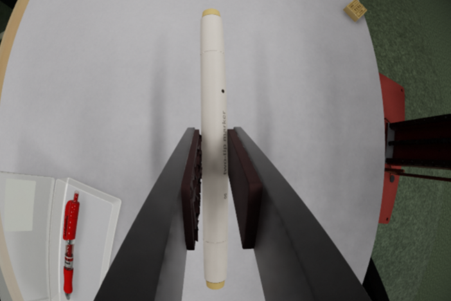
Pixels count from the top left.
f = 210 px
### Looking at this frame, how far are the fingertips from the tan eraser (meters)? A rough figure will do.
0.26

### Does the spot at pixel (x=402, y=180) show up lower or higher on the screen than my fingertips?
lower

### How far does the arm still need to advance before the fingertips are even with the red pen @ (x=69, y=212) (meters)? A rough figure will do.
0.05

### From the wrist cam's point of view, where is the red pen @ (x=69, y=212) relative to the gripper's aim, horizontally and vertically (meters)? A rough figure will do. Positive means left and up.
(0.14, -0.08)

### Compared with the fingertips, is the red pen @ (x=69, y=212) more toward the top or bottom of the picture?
bottom

